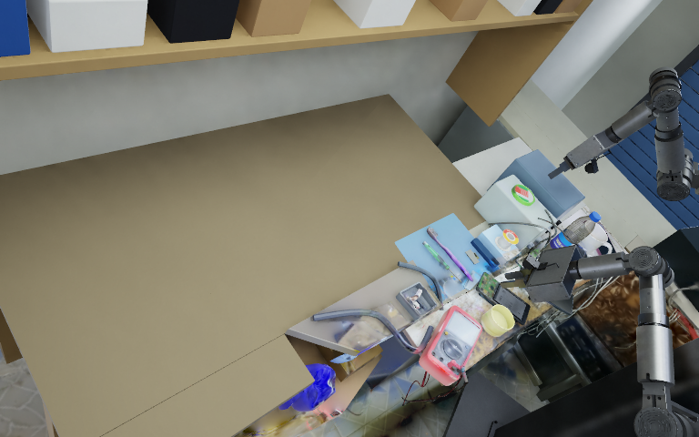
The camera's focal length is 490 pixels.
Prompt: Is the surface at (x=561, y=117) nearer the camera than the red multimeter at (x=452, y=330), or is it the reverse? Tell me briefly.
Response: Looks like the red multimeter at (x=452, y=330).

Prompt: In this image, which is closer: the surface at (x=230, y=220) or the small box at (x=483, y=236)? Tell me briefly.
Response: Going with the surface at (x=230, y=220).

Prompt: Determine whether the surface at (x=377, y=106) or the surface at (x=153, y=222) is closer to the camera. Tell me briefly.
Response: Closer: the surface at (x=153, y=222)

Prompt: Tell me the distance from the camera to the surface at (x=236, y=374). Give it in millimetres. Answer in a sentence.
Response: Its depth is about 892mm.

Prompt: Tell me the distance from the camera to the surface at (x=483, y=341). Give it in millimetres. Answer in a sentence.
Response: It's 1165mm away.

